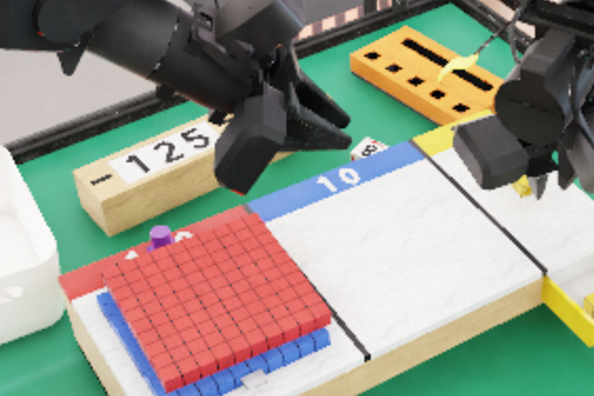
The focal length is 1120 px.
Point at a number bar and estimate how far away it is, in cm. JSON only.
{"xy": [203, 140], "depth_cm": 116.6}
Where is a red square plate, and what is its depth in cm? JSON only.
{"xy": [262, 304], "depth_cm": 90.1}
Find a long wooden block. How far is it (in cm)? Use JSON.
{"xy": [161, 194], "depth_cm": 113.7}
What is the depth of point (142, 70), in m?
0.782
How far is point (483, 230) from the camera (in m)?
1.015
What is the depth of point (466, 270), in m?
0.976
